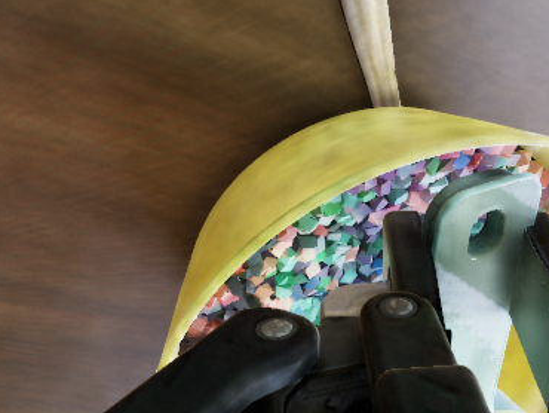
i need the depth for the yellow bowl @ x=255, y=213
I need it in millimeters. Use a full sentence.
Seen from the camera, the yellow bowl @ x=255, y=213 lies at a depth of 229 millimeters.
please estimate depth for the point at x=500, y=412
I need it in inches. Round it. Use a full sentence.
From the viewpoint of this photo, the point at x=500, y=412 is 8 inches away.
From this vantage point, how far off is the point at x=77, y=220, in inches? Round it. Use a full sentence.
Measured from the camera, the point at x=77, y=220 is 11 inches away.
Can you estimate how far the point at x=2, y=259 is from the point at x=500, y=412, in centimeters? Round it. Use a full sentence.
The real-world distance between the point at x=500, y=412 and the point at x=2, y=259 is approximately 17 centimeters.
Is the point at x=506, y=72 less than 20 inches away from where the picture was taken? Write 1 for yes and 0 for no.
1
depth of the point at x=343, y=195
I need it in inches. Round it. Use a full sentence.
The point at x=343, y=195 sits 10 inches from the camera.
